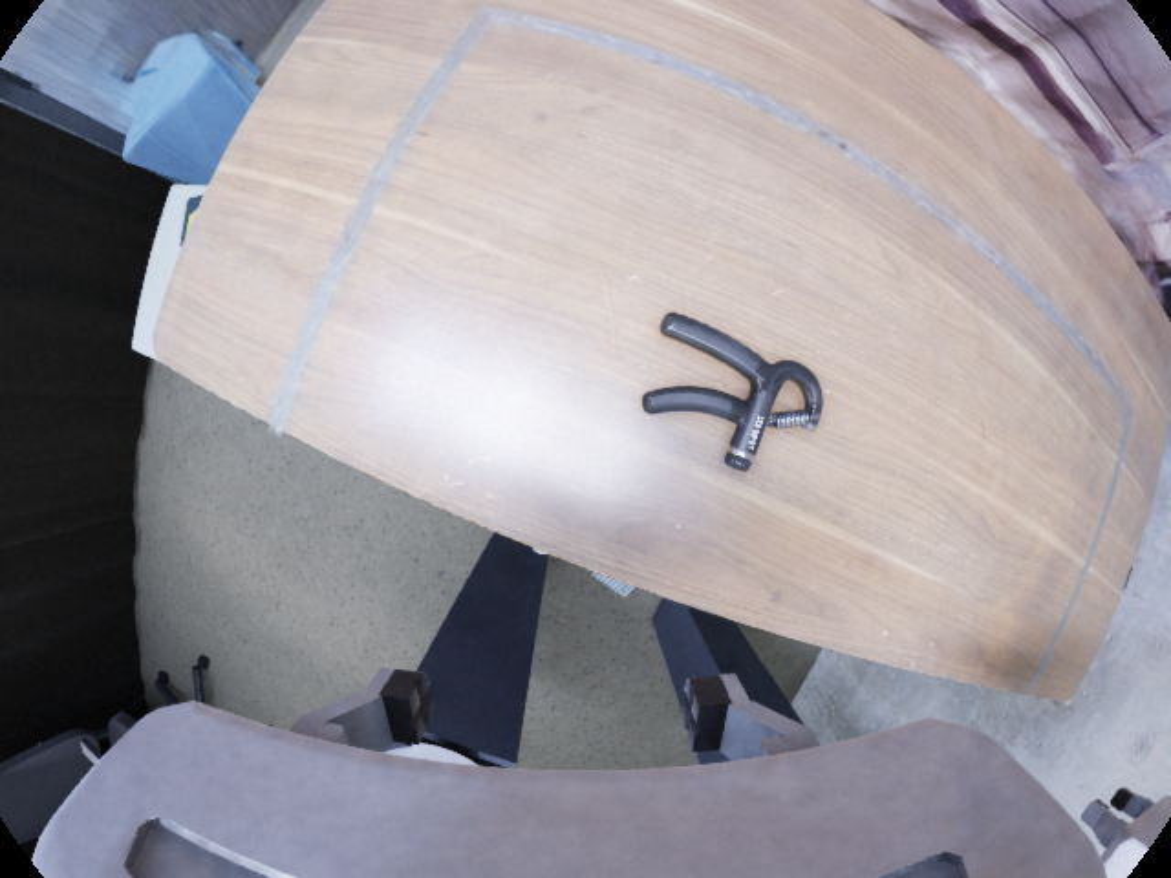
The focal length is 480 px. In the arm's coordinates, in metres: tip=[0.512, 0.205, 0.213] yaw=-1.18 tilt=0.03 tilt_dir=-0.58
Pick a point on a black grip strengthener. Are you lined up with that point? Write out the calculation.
Black grip strengthener: at (740, 452)
Where the gripper would land: (567, 502)
Offset right in the picture: about 0.138 m
Offset up in the picture: about 0.043 m
Picture right, in the arm's axes = (cos(yaw), sin(yaw)) = (cos(-1.18), sin(-1.18)) = (0.381, -0.925)
Picture up, in the arm's axes = (-sin(yaw), cos(yaw)) = (0.925, 0.381)
Move = offset right * picture right + offset up * picture up = 0.138 * (0.381, -0.925) + 0.043 * (0.925, 0.381) = (0.092, -0.111) m
New position = tip + move = (0.512, 0.205) + (0.092, -0.111) = (0.604, 0.094) m
Length of the move = sqrt(0.092^2 + (-0.111)^2) = 0.144 m
Lined up (within 0.02 m)? 0.144 >= 0.02, so no
